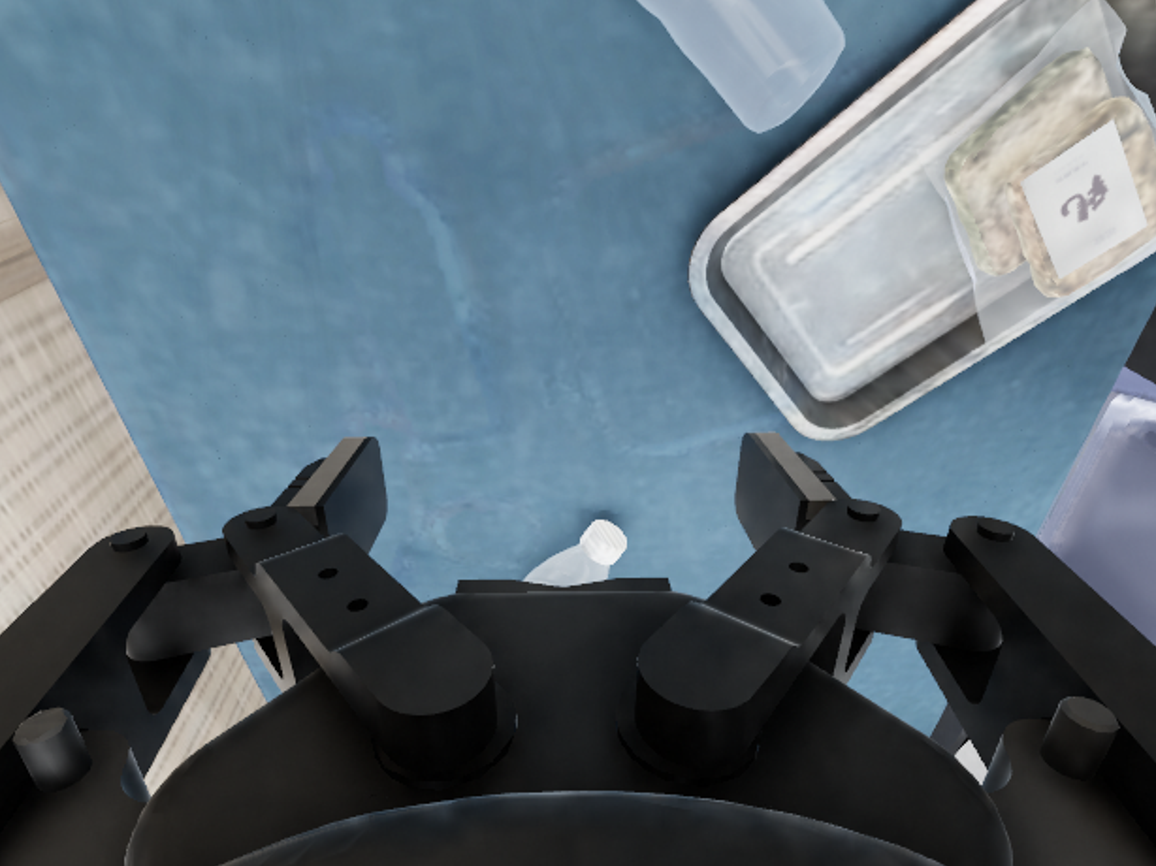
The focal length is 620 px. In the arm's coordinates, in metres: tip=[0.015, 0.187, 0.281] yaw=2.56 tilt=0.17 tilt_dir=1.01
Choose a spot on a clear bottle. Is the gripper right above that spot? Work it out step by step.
Clear bottle: at (720, 25)
Going straight down, the gripper lands at: (554, 216)
Offset right in the image ≈ 0.074 m
Offset up in the image ≈ 0.089 m
Image right, in the arm's axes = (cos(yaw), sin(yaw)) = (cos(2.56), sin(2.56)) = (-0.836, 0.549)
Image up, in the arm's axes = (-sin(yaw), cos(yaw)) = (-0.549, -0.836)
Move = offset right · image right + offset up · image up = 0.074 · (-0.836, 0.549) + 0.089 · (-0.549, -0.836) = (-0.111, -0.034) m
New position = tip + move = (0.015, 0.187) + (-0.111, -0.034) = (-0.096, 0.153) m
Distance to move = √((-0.111)² + (-0.034)²) = 0.116 m
Lined up (within 0.02 m)? 0.116 ≥ 0.02, so no
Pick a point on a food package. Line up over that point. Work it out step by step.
Food package: at (1059, 145)
Going straight down, the gripper lands at: (554, 216)
Offset right in the image ≈ 0.248 m
Offset up in the image ≈ 0.039 m
Image right, in the arm's axes = (cos(yaw), sin(yaw)) = (cos(2.56), sin(2.56)) = (-0.836, 0.549)
Image up, in the arm's axes = (-sin(yaw), cos(yaw)) = (-0.549, -0.836)
Move = offset right · image right + offset up · image up = 0.248 · (-0.836, 0.549) + 0.039 · (-0.549, -0.836) = (-0.229, 0.104) m
New position = tip + move = (0.015, 0.187) + (-0.229, 0.104) = (-0.214, 0.291) m
Distance to move = √((-0.229)² + 0.104²) = 0.252 m
Lined up before the move (within 0.02 m)? 0.252 ≥ 0.02, so no
